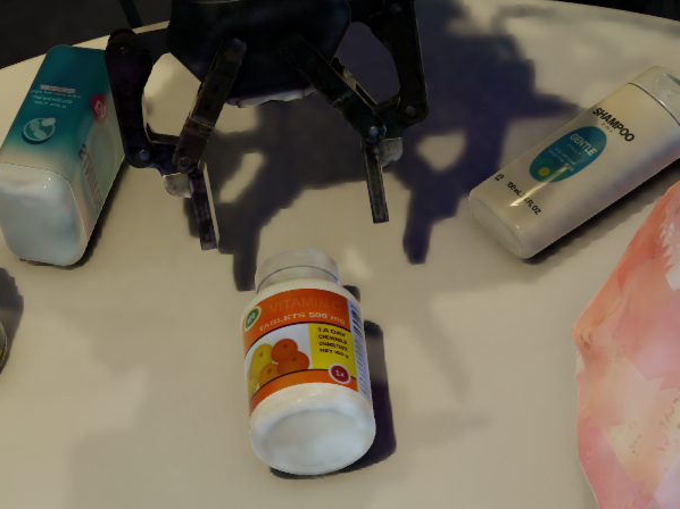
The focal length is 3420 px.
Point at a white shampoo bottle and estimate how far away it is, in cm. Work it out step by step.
Pixel: (556, 174)
Endpoints: (489, 232), (667, 110)
Size in pixels = √((667 − 489)² + (232 − 110)²) = 216 px
Real size ≈ 10.1 cm
Depth = focal length × real size ÷ size in pixels = 3420 × 10.1 ÷ 216 = 159.9 cm
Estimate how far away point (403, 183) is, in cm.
164.1
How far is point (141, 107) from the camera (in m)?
1.543
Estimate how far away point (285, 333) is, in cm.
152.2
